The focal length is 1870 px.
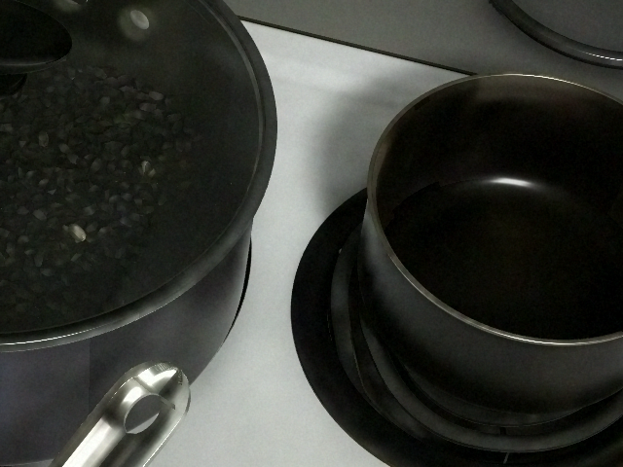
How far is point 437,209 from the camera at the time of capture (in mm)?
888

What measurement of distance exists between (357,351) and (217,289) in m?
0.137

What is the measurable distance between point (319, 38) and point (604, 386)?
0.261 m

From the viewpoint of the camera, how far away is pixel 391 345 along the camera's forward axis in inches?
32.24

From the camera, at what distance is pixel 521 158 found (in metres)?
0.894

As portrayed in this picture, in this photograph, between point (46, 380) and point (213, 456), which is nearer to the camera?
point (46, 380)

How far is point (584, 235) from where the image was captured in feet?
2.915

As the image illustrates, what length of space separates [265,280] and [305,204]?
50mm

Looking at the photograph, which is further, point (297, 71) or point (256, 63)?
point (297, 71)

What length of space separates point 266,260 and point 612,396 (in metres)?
0.175

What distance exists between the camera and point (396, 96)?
94.8cm

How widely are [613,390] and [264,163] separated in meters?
0.189

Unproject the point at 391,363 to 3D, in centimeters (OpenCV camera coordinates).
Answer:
(3.6, 5.8, 83.8)

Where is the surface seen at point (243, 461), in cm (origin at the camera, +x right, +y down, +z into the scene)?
(-2.9, 9.9, 81.3)

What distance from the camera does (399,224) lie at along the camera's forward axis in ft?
2.881

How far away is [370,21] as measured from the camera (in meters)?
0.975

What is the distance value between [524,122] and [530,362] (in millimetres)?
144

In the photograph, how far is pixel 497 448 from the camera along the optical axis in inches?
32.19

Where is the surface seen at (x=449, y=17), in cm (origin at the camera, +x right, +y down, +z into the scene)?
(7.2, -11.4, 98.2)

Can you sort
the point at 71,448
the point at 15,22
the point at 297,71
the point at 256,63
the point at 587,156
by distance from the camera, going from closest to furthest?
the point at 71,448 < the point at 15,22 < the point at 256,63 < the point at 587,156 < the point at 297,71

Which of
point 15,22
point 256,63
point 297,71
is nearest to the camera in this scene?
point 15,22

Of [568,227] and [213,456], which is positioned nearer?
[213,456]

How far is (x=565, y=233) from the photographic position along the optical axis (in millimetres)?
889
